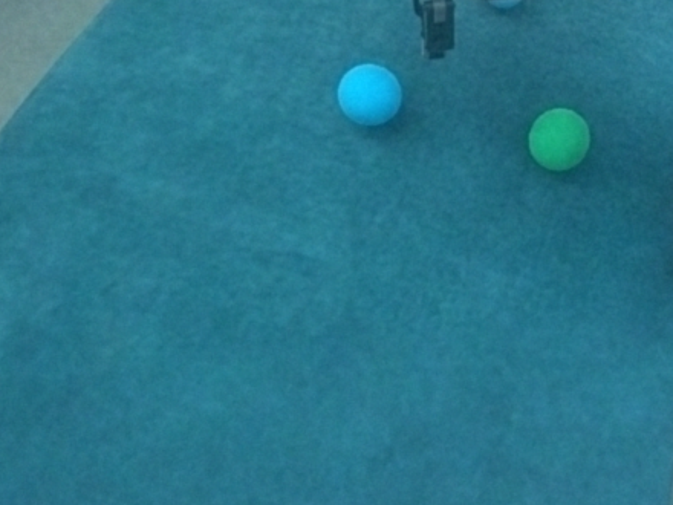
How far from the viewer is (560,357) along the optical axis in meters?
0.68

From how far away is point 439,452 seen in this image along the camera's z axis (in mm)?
670

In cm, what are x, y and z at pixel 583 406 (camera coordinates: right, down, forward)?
(22.4, 14.0, 66.5)

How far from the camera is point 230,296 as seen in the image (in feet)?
2.41

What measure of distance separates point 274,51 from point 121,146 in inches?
6.82

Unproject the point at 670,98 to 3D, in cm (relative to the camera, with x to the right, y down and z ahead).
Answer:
(37.2, -16.7, 75.3)

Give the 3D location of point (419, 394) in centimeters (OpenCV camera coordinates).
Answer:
(8.0, 12.2, 68.7)

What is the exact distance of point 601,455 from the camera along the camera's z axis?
25.59 inches

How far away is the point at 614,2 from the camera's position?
0.80 metres

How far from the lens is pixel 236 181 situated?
2.535 feet

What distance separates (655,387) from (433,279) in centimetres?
23.1

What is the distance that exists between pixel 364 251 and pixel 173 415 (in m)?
0.20

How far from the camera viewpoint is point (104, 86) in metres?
0.82

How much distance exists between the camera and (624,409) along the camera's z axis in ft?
2.16

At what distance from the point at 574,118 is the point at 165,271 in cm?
40.4

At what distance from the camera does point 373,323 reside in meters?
0.71
